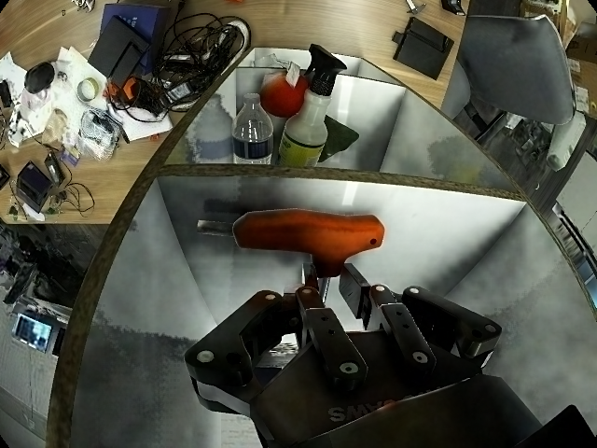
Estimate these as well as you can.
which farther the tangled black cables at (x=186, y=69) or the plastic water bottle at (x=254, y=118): The tangled black cables.
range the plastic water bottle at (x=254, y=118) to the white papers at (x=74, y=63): 75.1 cm.
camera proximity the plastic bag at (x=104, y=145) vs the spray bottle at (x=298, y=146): The spray bottle.
